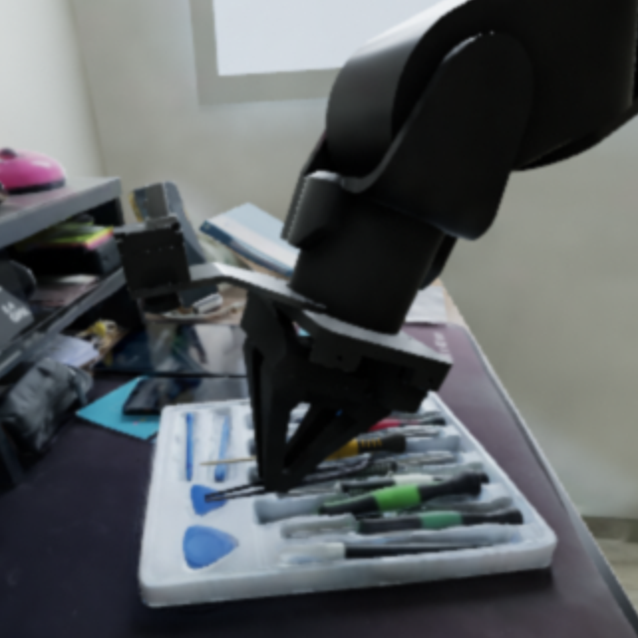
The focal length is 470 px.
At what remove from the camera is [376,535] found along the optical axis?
0.26m

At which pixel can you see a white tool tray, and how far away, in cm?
[171,507], 26.4 cm

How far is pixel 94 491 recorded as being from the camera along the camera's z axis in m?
0.30

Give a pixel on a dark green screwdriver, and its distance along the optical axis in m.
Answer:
(507, 517), 0.276 m

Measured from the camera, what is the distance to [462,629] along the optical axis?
0.710ft

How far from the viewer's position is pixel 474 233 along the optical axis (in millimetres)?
214

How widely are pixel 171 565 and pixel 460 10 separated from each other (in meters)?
0.26

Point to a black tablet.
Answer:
[205, 356]

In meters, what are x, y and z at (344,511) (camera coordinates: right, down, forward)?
(0.016, 0.125, 0.275)

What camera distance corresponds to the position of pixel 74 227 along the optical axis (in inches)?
20.87

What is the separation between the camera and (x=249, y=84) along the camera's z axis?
3.198ft

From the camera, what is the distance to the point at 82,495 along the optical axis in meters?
0.30

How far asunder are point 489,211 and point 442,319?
436 millimetres

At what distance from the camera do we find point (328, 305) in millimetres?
210

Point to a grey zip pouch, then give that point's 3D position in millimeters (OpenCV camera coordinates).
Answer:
(52, 390), at (-224, 65, 366)

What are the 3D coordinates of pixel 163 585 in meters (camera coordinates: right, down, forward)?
(-0.081, 0.141, 0.208)
